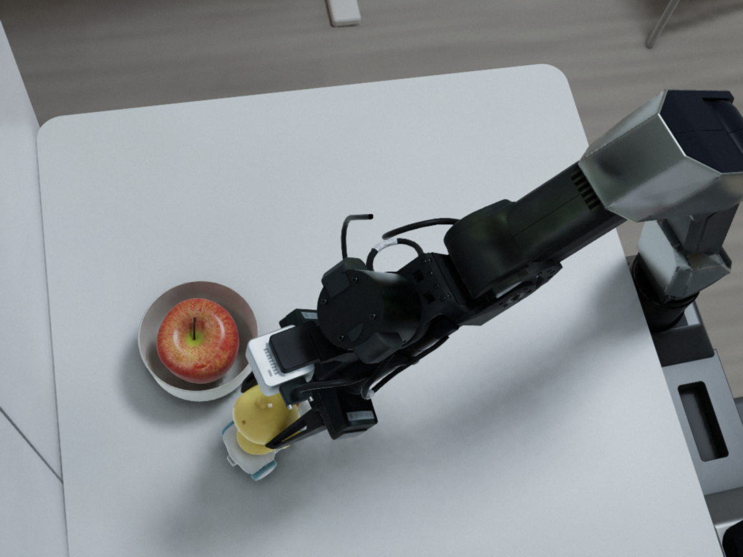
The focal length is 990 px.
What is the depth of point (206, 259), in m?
1.015
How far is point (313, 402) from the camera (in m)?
0.800
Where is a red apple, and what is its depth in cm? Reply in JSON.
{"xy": [195, 338], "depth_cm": 91.2}
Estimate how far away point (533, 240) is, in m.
0.717
